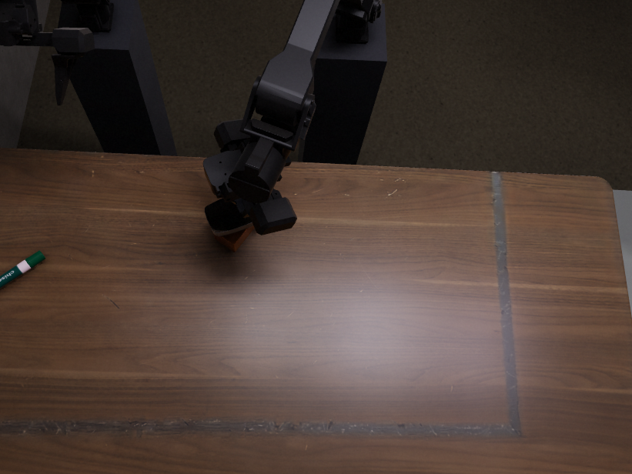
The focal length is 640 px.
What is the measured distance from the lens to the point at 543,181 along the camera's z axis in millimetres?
1196

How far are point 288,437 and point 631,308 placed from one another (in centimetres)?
115.7

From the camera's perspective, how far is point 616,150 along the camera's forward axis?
2261 mm

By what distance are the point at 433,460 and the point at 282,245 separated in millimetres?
427

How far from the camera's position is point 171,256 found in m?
1.09

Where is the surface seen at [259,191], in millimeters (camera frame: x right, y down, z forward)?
(-73, -57, 820)

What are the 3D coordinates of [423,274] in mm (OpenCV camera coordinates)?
(184, 64, 1112)

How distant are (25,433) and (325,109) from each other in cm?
87.6

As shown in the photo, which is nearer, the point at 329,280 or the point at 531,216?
the point at 329,280

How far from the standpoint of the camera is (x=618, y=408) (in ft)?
3.47

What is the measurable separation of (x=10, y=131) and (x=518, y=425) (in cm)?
175.4

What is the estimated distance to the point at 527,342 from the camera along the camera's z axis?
3.555 ft

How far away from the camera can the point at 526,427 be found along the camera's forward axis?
40.66 inches

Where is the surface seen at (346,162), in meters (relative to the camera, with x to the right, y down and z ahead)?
(0.077, -0.191, 1.663)

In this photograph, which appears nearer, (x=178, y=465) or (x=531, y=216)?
(x=178, y=465)

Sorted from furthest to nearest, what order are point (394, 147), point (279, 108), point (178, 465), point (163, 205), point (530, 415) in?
point (394, 147), point (163, 205), point (530, 415), point (178, 465), point (279, 108)

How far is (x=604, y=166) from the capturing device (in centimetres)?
223.3

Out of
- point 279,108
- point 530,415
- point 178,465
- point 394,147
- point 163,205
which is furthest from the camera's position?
point 394,147

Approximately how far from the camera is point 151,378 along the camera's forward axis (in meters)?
1.01

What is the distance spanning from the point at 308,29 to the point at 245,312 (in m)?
0.47

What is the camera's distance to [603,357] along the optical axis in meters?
1.08

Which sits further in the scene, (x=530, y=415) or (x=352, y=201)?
(x=352, y=201)

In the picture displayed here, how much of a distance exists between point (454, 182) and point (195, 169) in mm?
470
